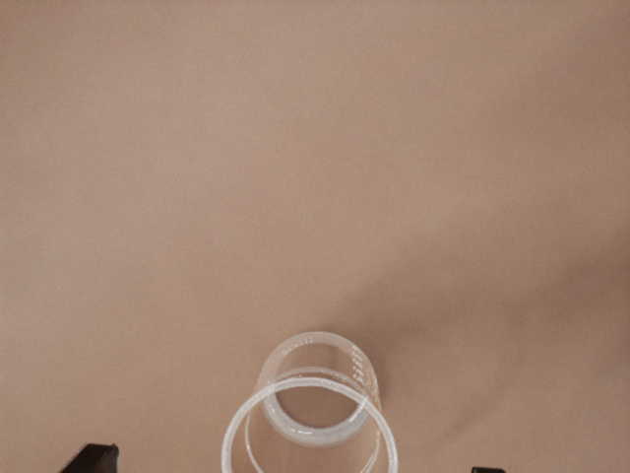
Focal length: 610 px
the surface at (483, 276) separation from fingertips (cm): 10.1
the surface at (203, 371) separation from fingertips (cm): 8.2
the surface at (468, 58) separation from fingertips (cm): 14.5
